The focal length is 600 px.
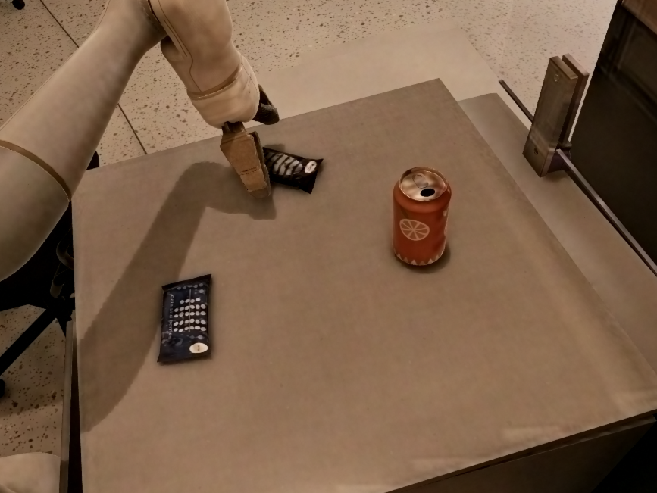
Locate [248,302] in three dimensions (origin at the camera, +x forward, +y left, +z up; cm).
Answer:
(77.1, 10.4, -7.2)

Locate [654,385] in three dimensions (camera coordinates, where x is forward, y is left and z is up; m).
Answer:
(0.678, -0.347, -0.149)

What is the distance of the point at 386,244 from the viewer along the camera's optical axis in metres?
0.816

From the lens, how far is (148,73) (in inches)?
100.53

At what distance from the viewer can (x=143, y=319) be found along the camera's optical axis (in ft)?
2.501

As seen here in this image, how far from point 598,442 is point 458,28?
2246 millimetres

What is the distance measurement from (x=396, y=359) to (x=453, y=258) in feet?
0.542

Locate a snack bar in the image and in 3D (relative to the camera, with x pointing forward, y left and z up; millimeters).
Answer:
(179, 341), at (723, 182, -116)

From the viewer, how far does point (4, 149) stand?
0.501 m

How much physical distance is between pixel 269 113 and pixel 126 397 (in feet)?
1.448

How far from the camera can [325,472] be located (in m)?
0.635

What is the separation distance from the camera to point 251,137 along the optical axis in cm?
77.7

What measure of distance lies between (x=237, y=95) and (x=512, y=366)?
0.456 meters

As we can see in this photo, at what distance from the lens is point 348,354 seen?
0.718 metres

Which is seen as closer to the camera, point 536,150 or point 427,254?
point 427,254

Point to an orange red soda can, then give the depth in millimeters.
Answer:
(430, 194), 709 millimeters

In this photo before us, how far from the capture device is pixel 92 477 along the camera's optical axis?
641 mm

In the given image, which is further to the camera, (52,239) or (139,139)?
(139,139)

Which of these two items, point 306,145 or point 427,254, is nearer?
point 427,254
